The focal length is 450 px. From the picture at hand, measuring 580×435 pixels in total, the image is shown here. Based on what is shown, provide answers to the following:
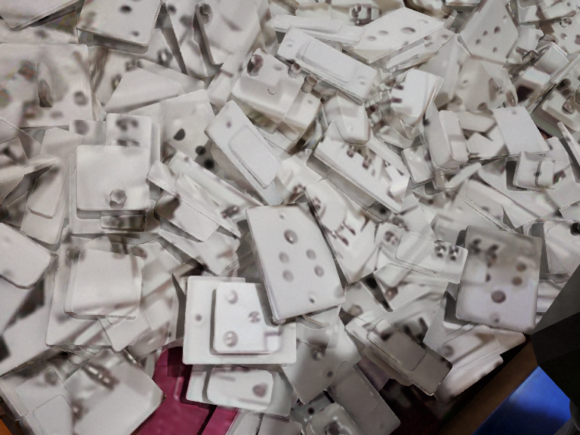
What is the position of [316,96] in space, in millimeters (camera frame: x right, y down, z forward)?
(16, -71, 264)

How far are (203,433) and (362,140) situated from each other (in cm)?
18.2

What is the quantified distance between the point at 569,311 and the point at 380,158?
16.1 centimetres

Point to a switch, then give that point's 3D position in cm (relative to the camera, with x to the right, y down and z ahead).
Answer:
(242, 148), at (-2.4, -3.5, 22.7)

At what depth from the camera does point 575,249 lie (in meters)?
0.261

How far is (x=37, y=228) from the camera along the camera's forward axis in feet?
0.747

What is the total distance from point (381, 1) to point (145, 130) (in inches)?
7.66

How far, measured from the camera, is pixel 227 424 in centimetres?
23.6

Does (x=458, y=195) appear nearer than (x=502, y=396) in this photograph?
No

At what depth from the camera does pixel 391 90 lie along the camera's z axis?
26.8 cm

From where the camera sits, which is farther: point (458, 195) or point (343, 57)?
point (458, 195)

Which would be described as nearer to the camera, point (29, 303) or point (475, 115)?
point (29, 303)

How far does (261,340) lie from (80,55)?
0.183m

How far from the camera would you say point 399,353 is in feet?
0.792

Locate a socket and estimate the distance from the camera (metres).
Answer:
[277,232], 0.226 metres

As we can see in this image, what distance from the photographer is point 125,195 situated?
0.211 m

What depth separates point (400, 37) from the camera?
0.281m

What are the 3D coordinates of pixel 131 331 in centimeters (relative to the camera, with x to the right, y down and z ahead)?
(-8.3, 5.9, 23.4)

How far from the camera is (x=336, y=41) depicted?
10.50 inches
